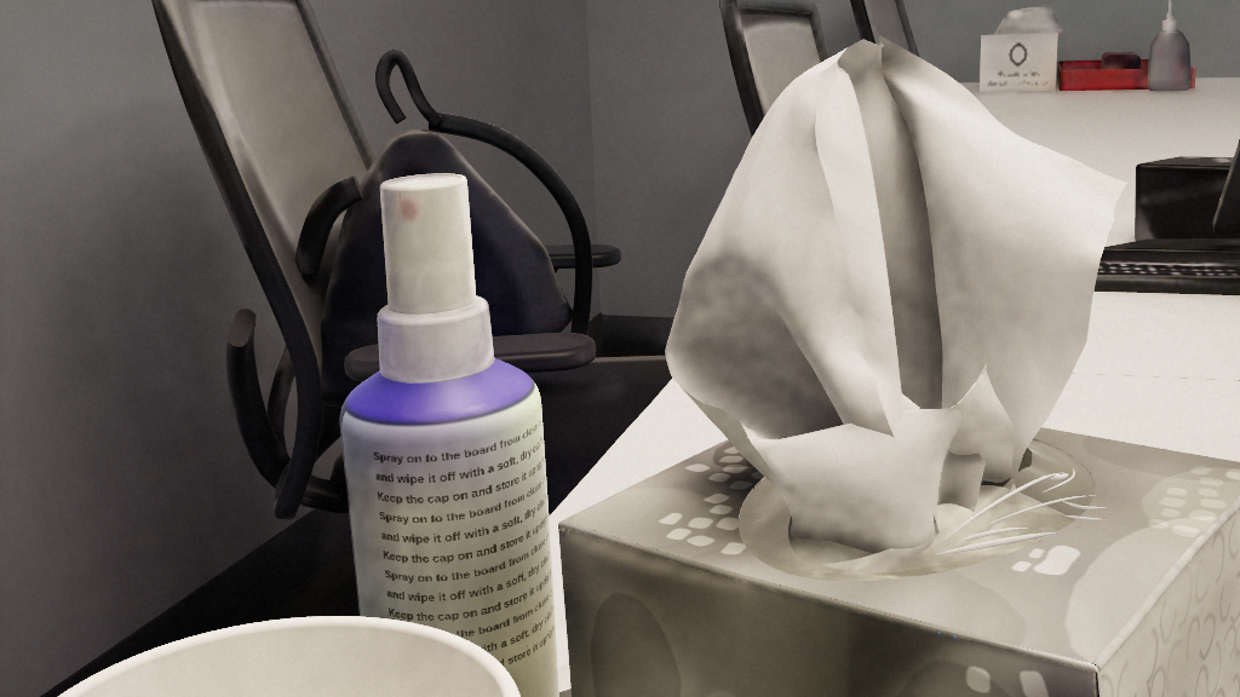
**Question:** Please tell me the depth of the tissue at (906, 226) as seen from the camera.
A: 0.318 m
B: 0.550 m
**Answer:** A

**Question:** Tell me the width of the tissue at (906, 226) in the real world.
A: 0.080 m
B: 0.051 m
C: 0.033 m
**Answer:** A

